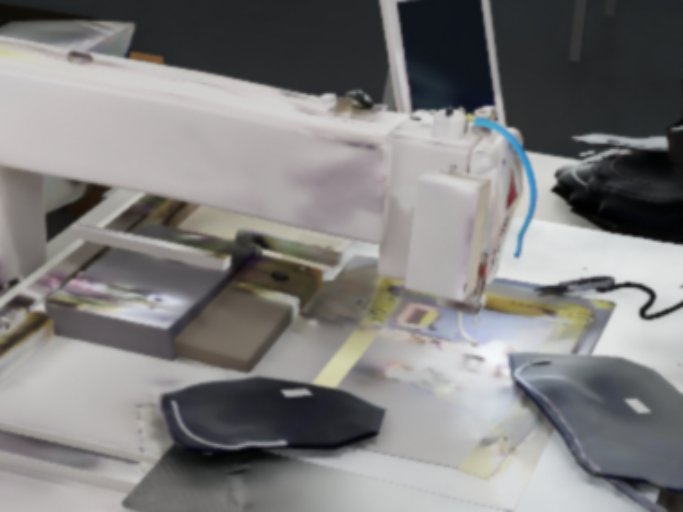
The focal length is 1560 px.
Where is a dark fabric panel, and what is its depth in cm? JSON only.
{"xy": [198, 428], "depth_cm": 171.5}
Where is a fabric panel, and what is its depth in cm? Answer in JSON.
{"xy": [577, 394], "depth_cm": 181.9}
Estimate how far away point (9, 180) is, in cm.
200.2
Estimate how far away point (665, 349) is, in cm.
197.5
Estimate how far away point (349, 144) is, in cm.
175.8
